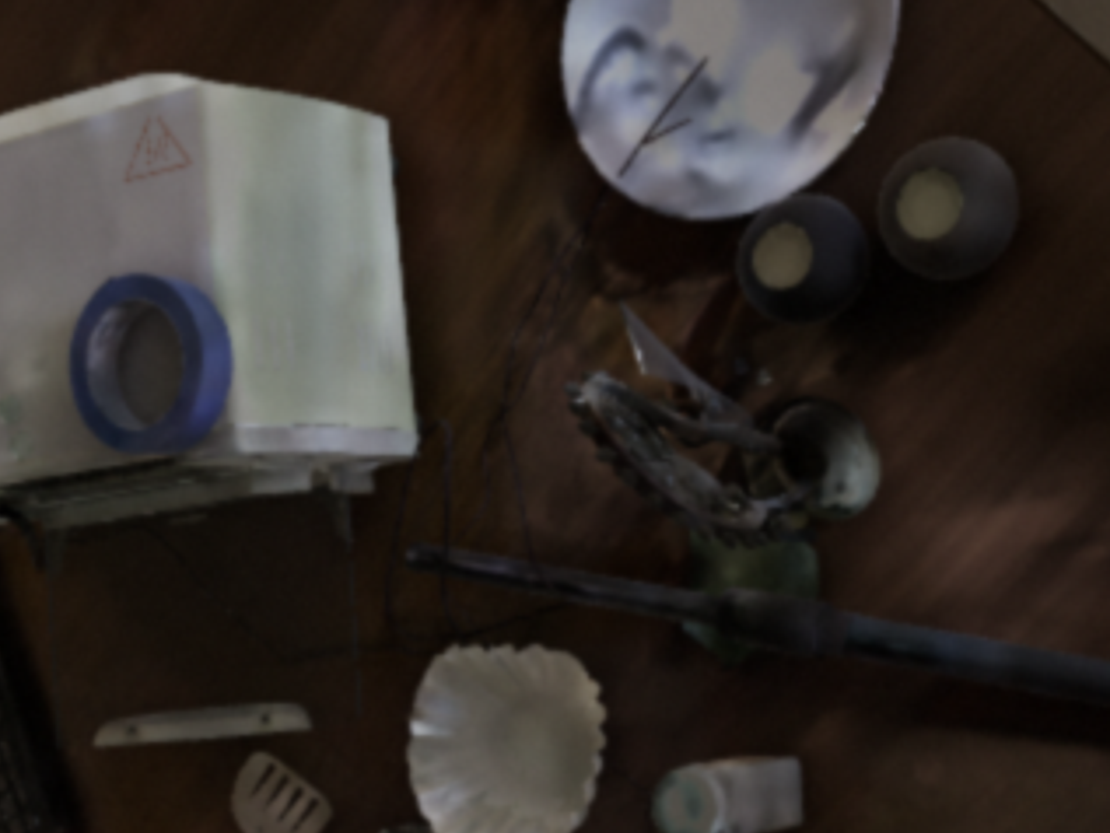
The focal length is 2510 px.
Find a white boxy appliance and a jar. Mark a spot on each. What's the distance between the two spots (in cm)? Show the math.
White boxy appliance: at (176, 180), depth ~ 151.2 cm
Jar: at (684, 792), depth ~ 144.1 cm
Difference in the image plane ~ 47.2 cm
Depth difference = 151.2 - 144.1 = 7.1 cm
Distance = sqrt(difference in the image plane**2 + depth difference**2) = sqrt(47.2**2 + 7.1**2) = 47.7 cm
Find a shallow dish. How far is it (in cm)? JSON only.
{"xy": [779, 68], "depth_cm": 148.7}
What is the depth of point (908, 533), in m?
1.463
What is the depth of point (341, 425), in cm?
156.2
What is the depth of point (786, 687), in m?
1.516
